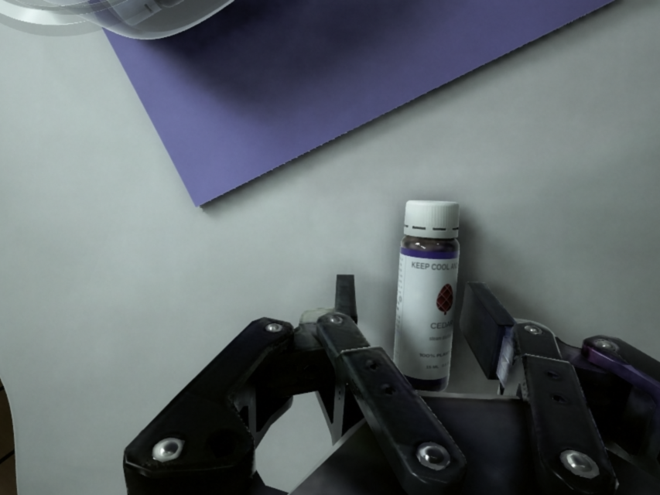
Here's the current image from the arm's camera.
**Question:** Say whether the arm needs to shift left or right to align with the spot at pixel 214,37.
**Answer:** Left

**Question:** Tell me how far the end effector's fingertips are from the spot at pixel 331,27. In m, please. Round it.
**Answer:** 0.12 meters

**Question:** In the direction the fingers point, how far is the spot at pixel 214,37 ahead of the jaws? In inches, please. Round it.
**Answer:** 1 inch

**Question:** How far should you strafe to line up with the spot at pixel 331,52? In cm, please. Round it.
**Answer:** 3 centimeters to the left

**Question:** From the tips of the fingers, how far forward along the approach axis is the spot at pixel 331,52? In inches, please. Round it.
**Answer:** 1 inch

